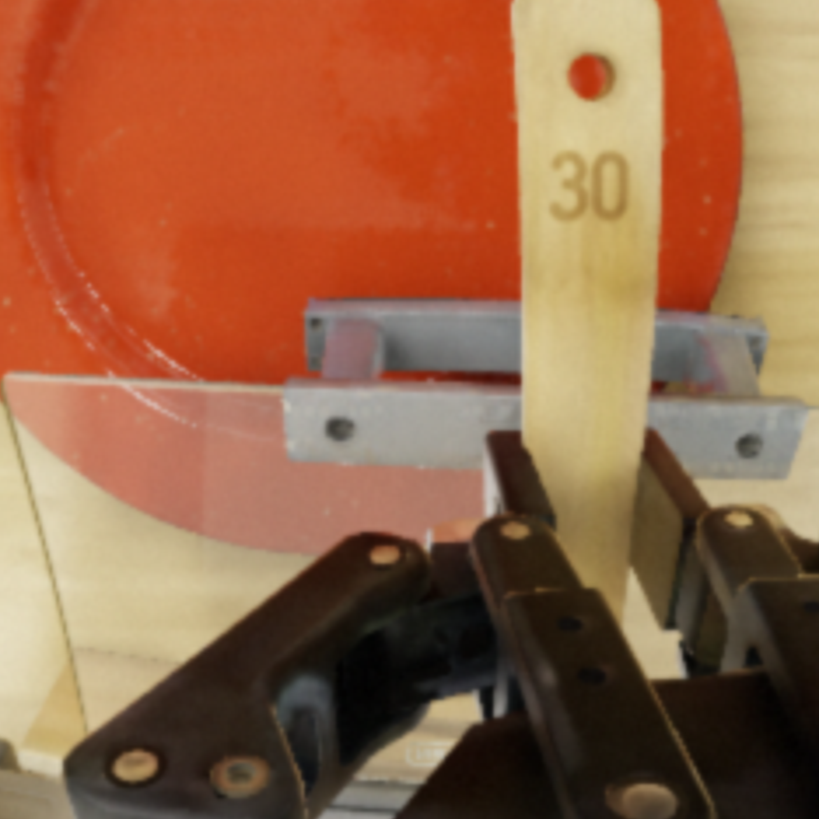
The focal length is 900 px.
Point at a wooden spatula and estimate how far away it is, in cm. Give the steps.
Location: (586, 334)
Endpoints: (521, 299), (653, 299)
Apparent span = 653 − 521 = 132 px
Actual span ≈ 2.2 cm
Depth = focal length × actual span / apparent span = 900 × 2.2 / 132 = 15.0 cm
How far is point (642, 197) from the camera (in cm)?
14.1
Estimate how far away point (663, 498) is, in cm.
14.0
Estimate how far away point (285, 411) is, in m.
0.218
